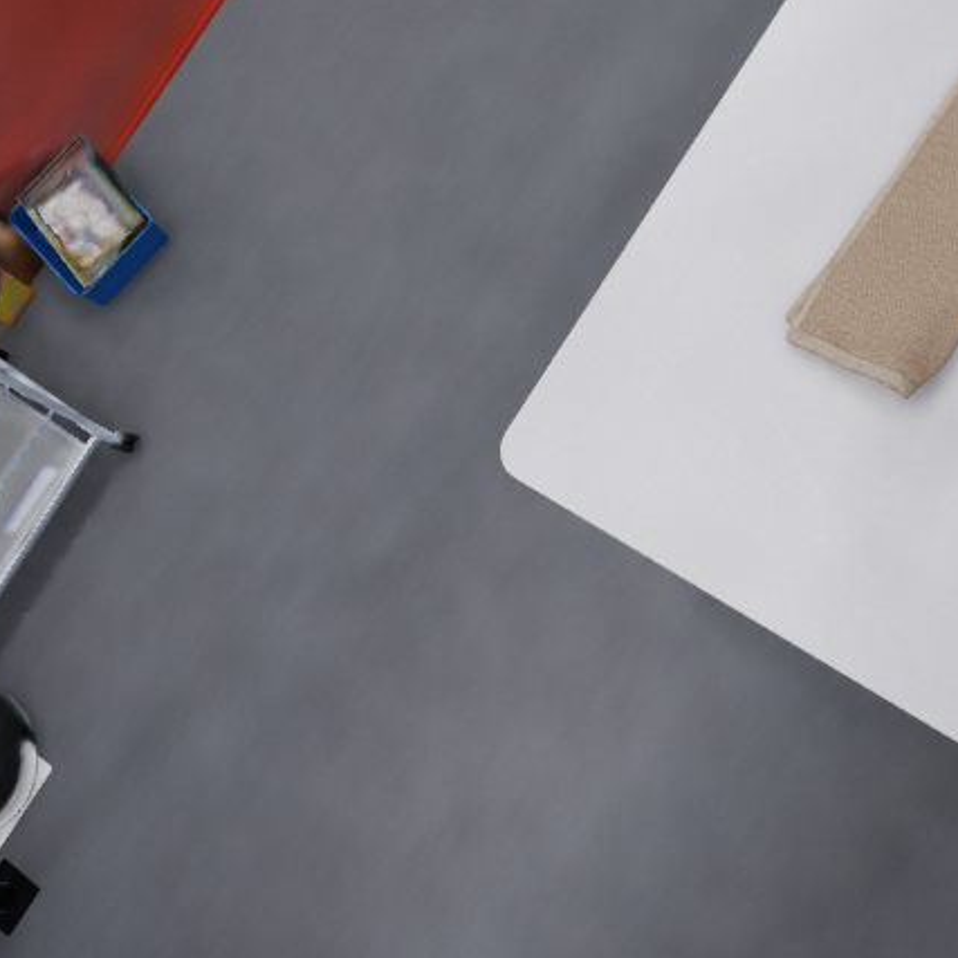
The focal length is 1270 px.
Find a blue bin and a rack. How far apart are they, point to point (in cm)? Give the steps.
Blue bin: pixel (99, 225), depth: about 250.8 cm
Rack: pixel (21, 503), depth: about 240.6 cm
Offset across the image: about 56.3 cm
Depth offset = 250.8 - 240.6 = 10.2 cm
Straight-line distance = sqrt(offset across the image^2 + depth offset^2) = sqrt(56.3^2 + 10.2^2) = 57.2 cm
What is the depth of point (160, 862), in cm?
225.3
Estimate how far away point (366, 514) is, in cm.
231.1
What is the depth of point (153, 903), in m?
2.238
